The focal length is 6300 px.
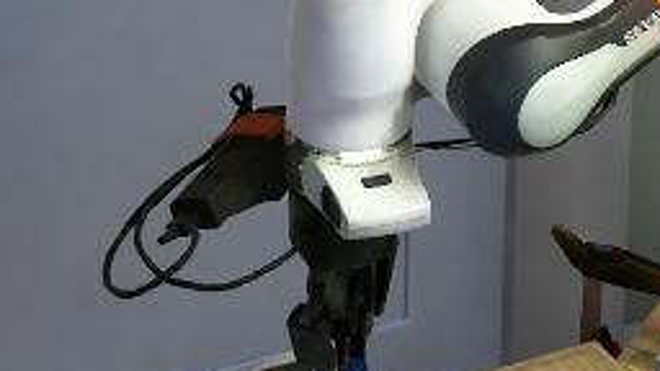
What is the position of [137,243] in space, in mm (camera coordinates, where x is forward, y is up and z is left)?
(4355, -40, 133)

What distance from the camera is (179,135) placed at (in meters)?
6.015

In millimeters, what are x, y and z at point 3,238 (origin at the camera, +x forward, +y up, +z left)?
(5981, -50, 309)

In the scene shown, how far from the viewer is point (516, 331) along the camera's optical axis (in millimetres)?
6299

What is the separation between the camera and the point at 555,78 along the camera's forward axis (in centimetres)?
428.1

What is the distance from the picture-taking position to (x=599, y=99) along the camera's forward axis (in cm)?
432.3

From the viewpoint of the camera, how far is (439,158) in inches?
242.54

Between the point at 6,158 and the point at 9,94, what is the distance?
70 mm

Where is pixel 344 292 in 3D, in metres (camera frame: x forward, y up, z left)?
(4.423, -0.075, -0.010)

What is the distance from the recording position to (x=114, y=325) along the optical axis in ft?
20.000

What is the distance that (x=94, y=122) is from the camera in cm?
596.1

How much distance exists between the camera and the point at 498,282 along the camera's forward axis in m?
6.276

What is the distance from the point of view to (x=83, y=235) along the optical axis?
6.023 meters
